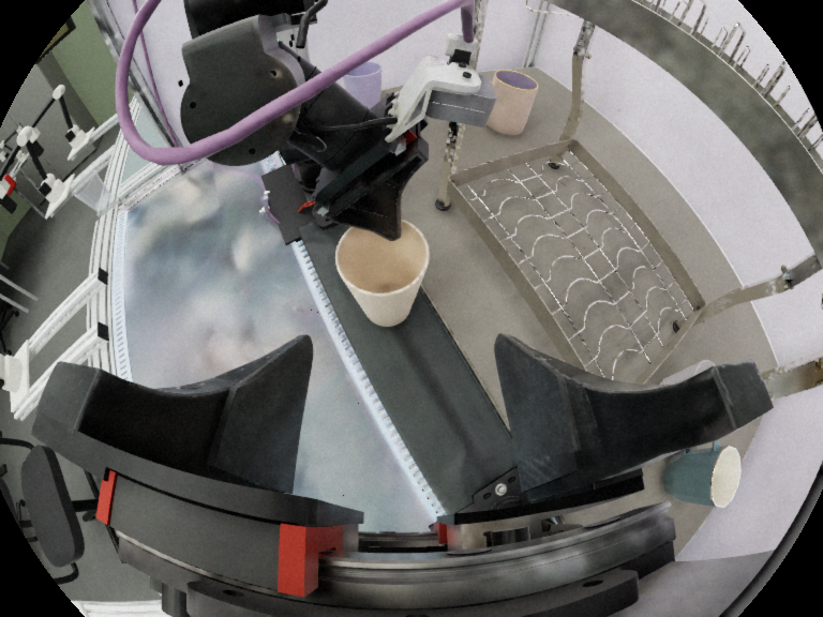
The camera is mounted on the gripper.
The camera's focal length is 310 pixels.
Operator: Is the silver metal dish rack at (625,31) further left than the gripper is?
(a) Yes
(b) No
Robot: (b) No
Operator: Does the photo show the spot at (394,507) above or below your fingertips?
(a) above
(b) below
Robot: (b) below
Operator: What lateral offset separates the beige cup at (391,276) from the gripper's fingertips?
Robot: left: 17 mm
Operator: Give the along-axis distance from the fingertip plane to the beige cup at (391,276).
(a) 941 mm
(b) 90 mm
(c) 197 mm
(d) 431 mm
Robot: (c) 197 mm
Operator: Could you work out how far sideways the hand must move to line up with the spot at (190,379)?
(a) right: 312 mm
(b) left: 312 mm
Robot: (b) left: 312 mm
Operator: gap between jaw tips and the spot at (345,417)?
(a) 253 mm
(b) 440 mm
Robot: (a) 253 mm
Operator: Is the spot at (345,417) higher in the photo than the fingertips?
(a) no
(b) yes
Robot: (a) no
